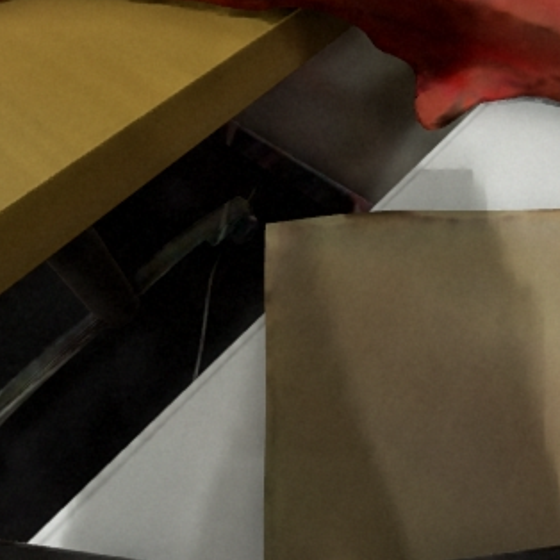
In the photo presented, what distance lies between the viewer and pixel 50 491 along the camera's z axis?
0.796 m

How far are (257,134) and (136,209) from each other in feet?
1.058

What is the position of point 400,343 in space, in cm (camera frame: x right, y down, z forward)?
(3.0, 1.4, 11.6)

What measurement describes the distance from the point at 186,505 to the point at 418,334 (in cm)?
6.4

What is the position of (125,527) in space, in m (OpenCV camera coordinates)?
(-0.031, 0.048, 0.103)

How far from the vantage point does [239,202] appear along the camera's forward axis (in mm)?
906

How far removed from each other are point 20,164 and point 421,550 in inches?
5.97

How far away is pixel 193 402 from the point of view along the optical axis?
0.113m

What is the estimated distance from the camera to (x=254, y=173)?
108.7 centimetres

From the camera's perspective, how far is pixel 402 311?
119mm

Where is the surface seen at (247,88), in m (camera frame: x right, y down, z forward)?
(-0.014, -0.085, 0.192)

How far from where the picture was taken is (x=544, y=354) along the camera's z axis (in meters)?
0.112

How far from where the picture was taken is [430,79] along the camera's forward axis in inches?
6.71

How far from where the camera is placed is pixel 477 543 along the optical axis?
9.7 cm

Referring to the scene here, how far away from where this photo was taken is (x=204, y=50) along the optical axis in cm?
17.4
